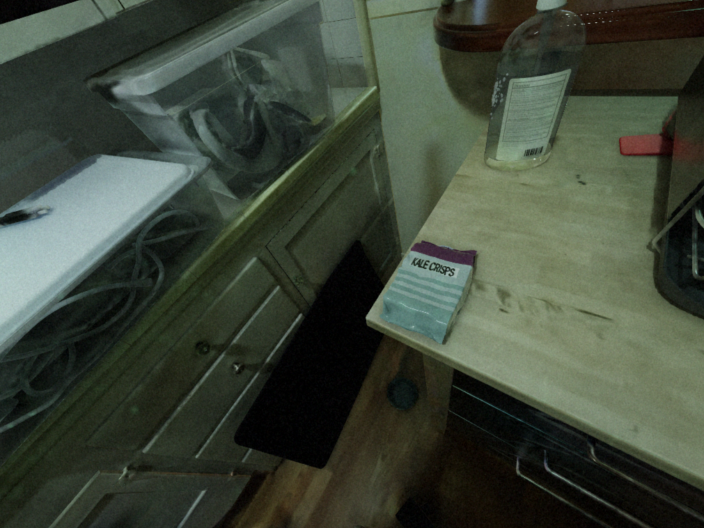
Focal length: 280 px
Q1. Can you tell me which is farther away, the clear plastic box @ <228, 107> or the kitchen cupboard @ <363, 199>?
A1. kitchen cupboard

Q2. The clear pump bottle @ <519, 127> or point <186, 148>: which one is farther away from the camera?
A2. point <186, 148>

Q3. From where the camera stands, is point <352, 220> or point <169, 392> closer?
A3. point <169, 392>

